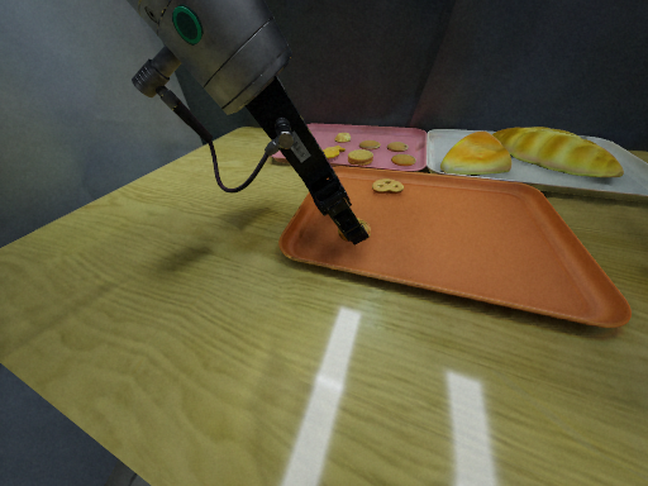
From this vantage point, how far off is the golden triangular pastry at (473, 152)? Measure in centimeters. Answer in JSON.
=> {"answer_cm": 31.2}
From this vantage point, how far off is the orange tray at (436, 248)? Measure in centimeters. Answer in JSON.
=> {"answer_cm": 22.0}
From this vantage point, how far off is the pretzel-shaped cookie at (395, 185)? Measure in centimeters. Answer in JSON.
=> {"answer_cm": 30.1}
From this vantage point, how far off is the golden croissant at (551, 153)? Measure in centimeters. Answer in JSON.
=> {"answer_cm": 31.2}
